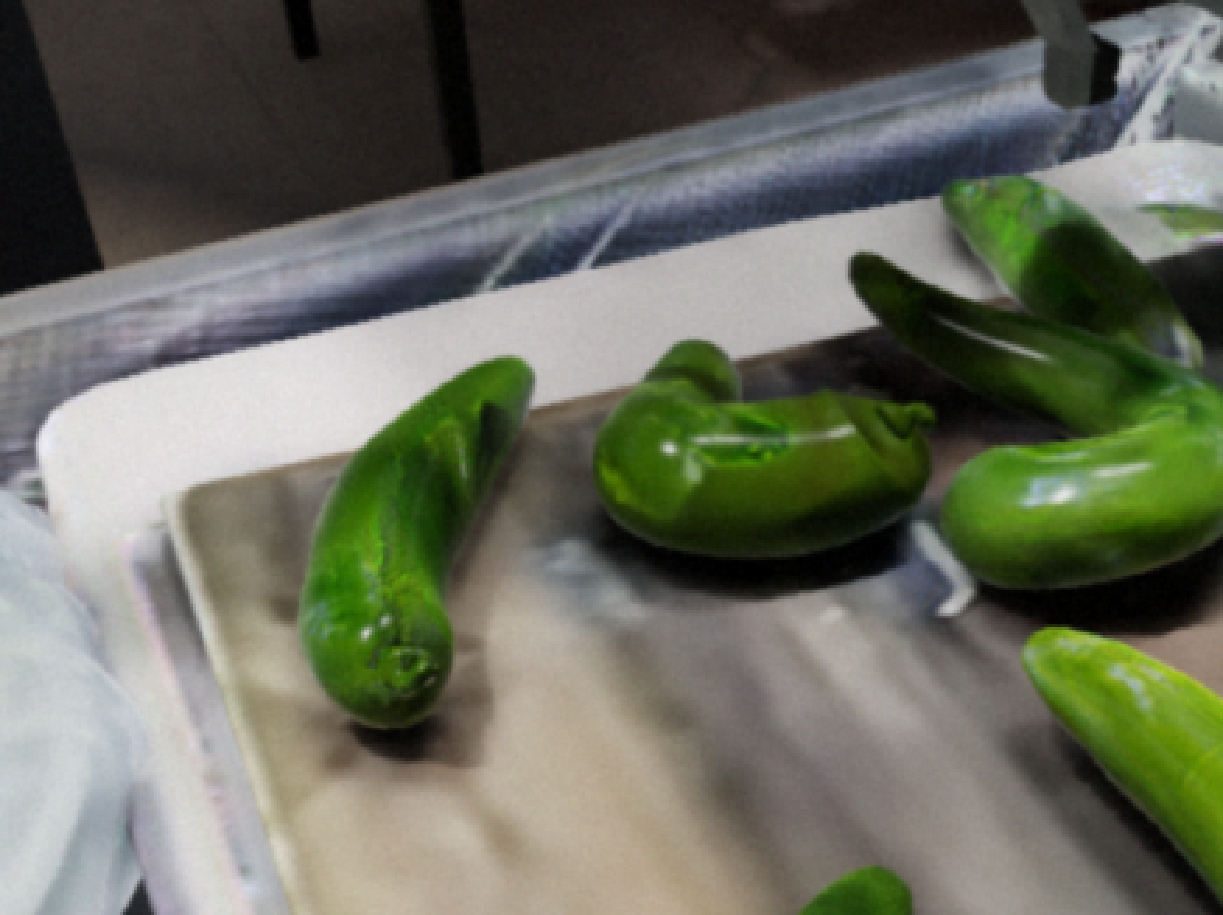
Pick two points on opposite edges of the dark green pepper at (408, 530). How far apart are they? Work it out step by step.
Real size: about 3.8 cm
Edges: (322, 505), (464, 547)
Size in pixels = sqrt((464 - 322)^2 + (547 - 505)^2) = 148 px
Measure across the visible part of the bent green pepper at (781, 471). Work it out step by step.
Real size: about 8.4 cm
Edges: (605, 420), (911, 509)
Size in pixels = sqrt((911 - 605)^2 + (509 - 420)^2) = 319 px
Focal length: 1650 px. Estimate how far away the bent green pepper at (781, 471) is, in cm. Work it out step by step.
Depth = focal length * real size / size in pixels = 1650 * 8.4 / 319 = 43.4 cm
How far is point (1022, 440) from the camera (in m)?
0.487
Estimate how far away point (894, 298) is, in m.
0.498
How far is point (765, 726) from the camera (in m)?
0.391
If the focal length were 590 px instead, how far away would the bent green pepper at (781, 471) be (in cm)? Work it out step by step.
Depth = focal length * real size / size in pixels = 590 * 8.4 / 319 = 15.5 cm
